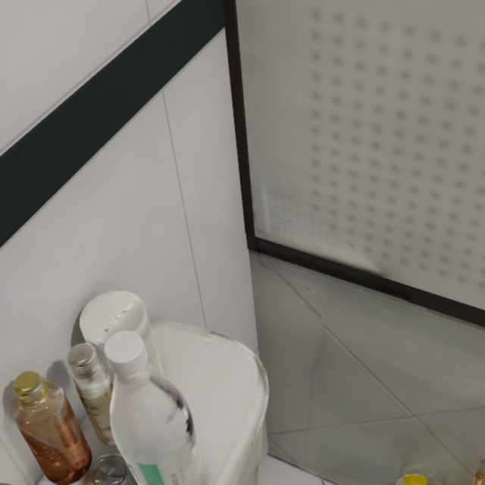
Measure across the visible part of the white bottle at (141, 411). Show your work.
Physical size ≈ 6.3 cm
Edges: (110, 418), (186, 402)
Size in pixels = √((186 - 110)² + (418 - 402)²) = 78 px
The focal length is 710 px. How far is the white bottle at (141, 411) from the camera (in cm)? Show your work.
Distance = focal length × physical size / size in pixels = 710 × 6.3 / 78 = 57.3 cm
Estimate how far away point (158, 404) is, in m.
0.55
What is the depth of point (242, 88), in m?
0.82
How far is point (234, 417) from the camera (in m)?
0.72
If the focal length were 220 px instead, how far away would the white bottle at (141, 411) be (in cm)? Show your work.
Distance = focal length × physical size / size in pixels = 220 × 6.3 / 78 = 17.8 cm
